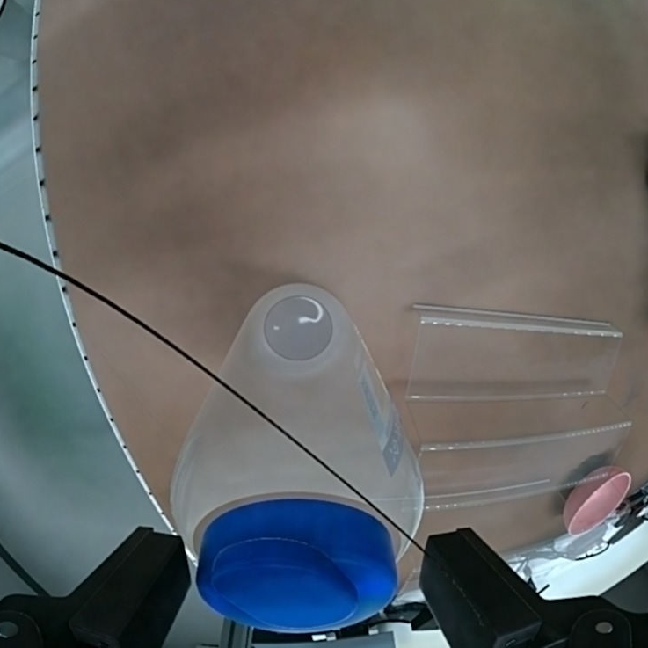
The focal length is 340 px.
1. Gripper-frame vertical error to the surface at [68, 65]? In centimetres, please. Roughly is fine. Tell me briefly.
Move 35 centimeters up.
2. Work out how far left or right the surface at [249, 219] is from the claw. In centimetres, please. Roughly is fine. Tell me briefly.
I'd say 5 centimeters left.
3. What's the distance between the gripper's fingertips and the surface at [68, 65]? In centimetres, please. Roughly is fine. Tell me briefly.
The surface at [68, 65] is 44 centimeters away.
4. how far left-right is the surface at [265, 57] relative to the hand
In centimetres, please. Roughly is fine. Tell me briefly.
3 centimeters left or so.
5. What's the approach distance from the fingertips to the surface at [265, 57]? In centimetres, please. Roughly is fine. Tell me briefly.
Roughly 12 centimeters ahead of the tips.
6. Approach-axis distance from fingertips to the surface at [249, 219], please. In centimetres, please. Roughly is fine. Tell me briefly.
That'd be 18 centimeters.
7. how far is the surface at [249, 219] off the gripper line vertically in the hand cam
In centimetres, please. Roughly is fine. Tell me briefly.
Estimate: 17 centimeters up.
